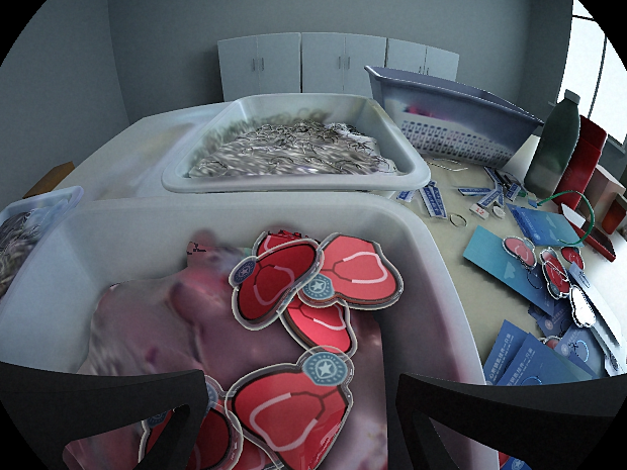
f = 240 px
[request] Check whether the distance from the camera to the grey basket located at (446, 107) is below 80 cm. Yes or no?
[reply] Yes.
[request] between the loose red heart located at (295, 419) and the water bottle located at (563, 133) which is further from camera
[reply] The water bottle, I'd say.
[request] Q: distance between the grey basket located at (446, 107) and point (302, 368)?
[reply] I get 42.2 cm.
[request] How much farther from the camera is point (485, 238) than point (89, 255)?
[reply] Estimated 8.6 cm.
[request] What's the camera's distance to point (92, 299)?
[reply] Maybe 16.2 cm.
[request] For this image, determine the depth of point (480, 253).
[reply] It's 22.9 cm away.
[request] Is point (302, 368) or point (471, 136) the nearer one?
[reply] Point (302, 368).
